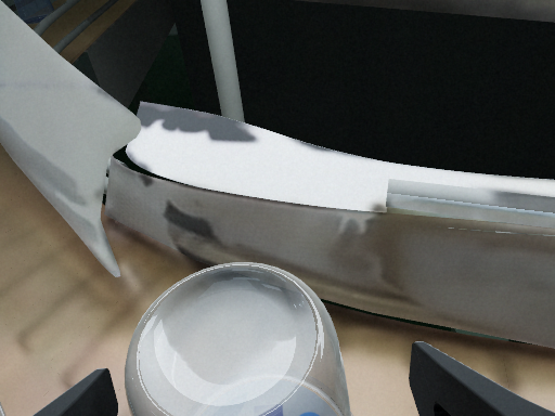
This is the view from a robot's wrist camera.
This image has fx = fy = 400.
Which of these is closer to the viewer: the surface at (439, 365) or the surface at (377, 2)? The surface at (377, 2).
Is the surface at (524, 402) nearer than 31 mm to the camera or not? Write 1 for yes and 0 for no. 0
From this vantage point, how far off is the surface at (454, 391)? Approximately 81 mm.
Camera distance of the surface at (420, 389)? Approximately 100 mm.
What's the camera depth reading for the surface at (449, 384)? Approximately 83 mm.
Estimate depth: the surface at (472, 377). Approximately 80 mm.
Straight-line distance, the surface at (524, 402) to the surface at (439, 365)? Approximately 19 mm.
